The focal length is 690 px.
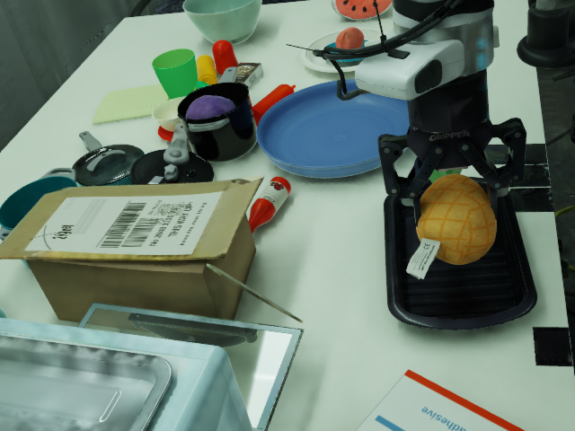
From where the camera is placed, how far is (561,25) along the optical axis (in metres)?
0.477

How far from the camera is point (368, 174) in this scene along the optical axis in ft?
3.210

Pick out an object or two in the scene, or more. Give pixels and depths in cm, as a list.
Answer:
- black pot [204,136]: 103.6 cm
- pineapple plushie [446,213]: 70.3 cm
- brown cardboard box [202,226]: 75.5 cm

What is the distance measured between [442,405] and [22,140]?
948 millimetres

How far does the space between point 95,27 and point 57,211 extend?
4.414ft

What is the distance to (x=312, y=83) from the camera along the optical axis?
122.4cm

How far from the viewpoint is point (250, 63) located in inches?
50.65

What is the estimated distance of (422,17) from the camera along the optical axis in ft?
1.905

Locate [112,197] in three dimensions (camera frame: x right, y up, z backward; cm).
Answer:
(-21.1, 2.1, -83.4)

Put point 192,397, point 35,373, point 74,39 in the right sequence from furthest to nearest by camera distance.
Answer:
point 74,39, point 35,373, point 192,397

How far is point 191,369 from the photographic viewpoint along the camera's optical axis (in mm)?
484

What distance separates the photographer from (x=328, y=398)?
692mm

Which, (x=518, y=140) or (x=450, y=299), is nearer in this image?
(x=518, y=140)

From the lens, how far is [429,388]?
613 millimetres

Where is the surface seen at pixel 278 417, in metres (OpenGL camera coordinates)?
(-0.009, -0.200, -0.684)

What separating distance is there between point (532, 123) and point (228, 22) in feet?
2.076

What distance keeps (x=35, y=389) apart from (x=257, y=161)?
24.05 inches

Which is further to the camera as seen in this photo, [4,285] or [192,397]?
[4,285]
